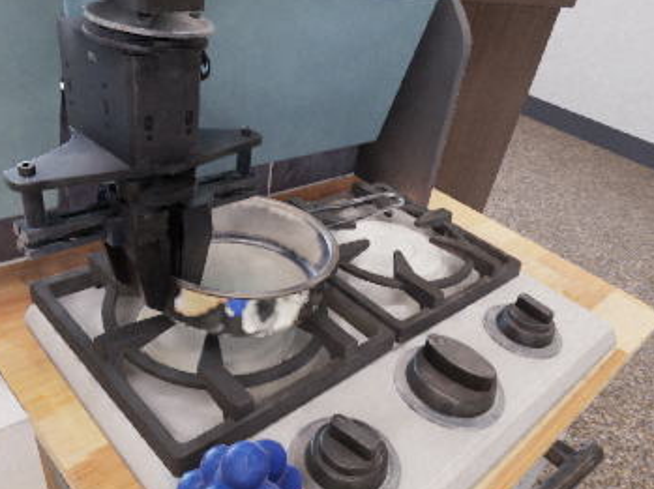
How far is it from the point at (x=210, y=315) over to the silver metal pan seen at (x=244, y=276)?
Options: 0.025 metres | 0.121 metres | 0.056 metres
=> 0.056 metres
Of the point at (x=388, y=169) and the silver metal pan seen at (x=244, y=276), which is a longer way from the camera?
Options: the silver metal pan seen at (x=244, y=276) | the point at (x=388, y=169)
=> the point at (x=388, y=169)
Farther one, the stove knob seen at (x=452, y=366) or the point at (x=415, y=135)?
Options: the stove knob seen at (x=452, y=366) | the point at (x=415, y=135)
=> the point at (x=415, y=135)
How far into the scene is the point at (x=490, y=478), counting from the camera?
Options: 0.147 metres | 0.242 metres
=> 0.242 metres
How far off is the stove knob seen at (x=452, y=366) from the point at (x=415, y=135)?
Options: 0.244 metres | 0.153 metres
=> 0.244 metres
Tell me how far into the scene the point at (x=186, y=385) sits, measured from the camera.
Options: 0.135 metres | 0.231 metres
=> 0.231 metres
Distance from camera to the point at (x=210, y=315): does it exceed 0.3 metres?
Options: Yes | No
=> No
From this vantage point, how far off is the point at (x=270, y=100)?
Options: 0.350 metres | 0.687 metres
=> 0.350 metres
